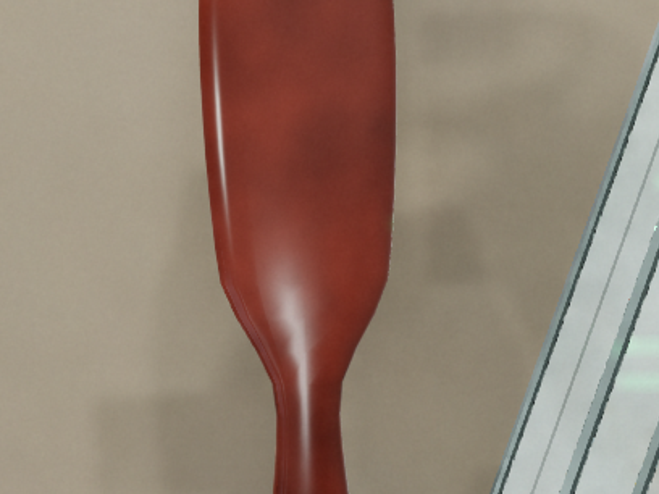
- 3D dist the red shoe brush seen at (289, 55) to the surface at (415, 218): 8.8 centimetres
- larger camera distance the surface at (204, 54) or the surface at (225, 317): the surface at (225, 317)
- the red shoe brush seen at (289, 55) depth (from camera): 13.4 centimetres
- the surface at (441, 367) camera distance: 21.6 centimetres
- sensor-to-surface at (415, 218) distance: 21.4 centimetres
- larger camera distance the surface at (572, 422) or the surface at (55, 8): the surface at (572, 422)
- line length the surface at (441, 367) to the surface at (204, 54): 11.6 centimetres
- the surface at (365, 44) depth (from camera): 13.5 centimetres
